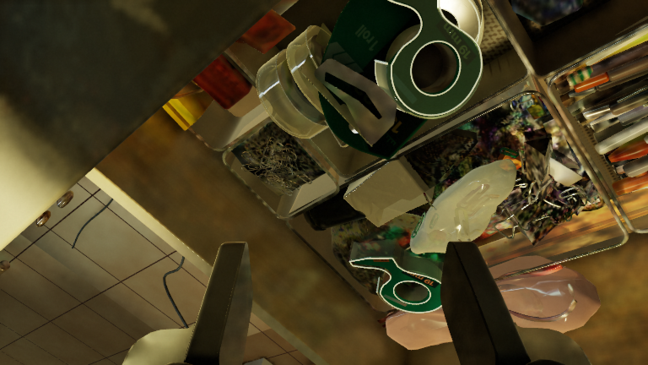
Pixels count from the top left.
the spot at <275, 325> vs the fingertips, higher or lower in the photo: lower
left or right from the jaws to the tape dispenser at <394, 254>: right
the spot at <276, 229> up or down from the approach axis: down
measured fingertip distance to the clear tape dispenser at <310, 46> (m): 0.203
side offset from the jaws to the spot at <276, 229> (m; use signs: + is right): -0.048
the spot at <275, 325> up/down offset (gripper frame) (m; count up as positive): -0.192
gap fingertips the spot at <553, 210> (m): 0.290
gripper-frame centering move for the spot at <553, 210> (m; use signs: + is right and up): (0.174, -0.119)
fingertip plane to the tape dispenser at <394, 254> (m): 0.191
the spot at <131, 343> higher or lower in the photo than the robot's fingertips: lower
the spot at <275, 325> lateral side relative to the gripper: left
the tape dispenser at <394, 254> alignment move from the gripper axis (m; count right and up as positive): (0.051, -0.157)
